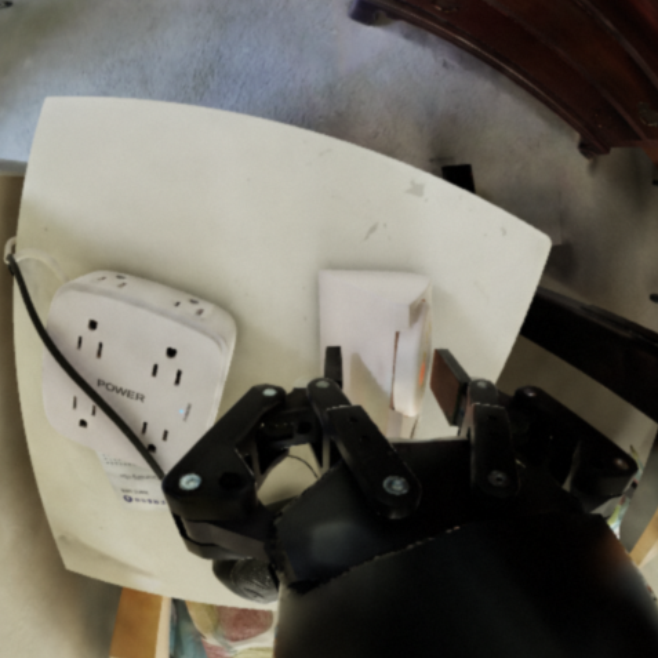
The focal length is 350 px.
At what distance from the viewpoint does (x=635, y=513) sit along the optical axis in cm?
33.2

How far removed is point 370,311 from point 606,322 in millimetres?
460

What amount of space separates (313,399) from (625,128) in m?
1.122

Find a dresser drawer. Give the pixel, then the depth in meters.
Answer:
[622, 88], 0.475 meters

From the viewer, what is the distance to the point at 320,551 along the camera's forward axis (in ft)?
0.200

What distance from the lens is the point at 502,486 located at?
0.225ft

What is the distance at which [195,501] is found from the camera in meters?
0.070

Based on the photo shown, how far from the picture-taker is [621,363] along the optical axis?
37.9 cm

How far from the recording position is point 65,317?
0.467ft

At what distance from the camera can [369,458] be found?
80 millimetres

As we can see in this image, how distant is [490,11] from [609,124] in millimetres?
476

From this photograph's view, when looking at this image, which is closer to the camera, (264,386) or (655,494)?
(264,386)

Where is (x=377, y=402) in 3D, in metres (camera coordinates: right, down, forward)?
(0.023, 0.034, 0.160)

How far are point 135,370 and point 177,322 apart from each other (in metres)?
0.036

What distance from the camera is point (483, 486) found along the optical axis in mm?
69

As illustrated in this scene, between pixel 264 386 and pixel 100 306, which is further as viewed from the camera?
pixel 100 306

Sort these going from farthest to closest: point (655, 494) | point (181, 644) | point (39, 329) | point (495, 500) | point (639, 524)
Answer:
point (181, 644) → point (639, 524) → point (655, 494) → point (39, 329) → point (495, 500)

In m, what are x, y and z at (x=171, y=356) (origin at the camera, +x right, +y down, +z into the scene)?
(-0.077, 0.013, 0.161)
